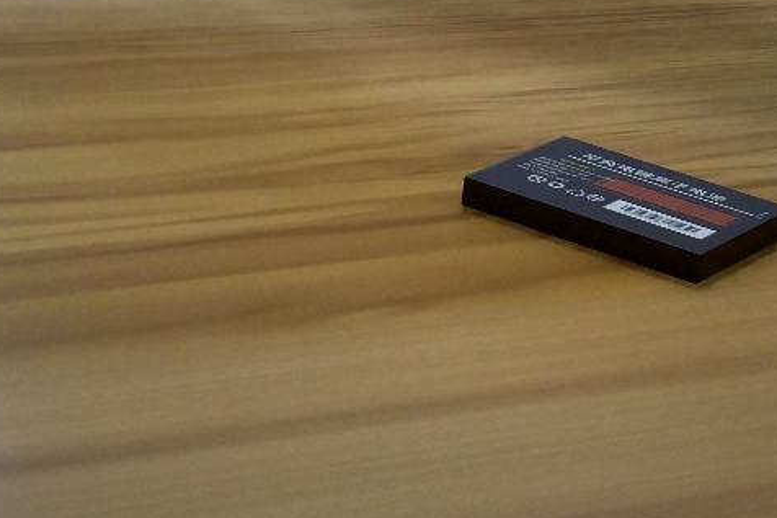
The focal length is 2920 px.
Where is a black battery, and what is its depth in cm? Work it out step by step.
Position in the image: (583, 203)
Opposite edges: (491, 165), (758, 250)
Size in the image = √((758 − 491)² + (250 − 165)²) = 280 px
True size ≈ 7.5 cm
Depth = focal length × true size ÷ size in the image = 2920 × 7.5 ÷ 280 = 78.2 cm
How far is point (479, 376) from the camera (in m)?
0.66
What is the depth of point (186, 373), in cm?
64.5
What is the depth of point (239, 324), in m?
0.67
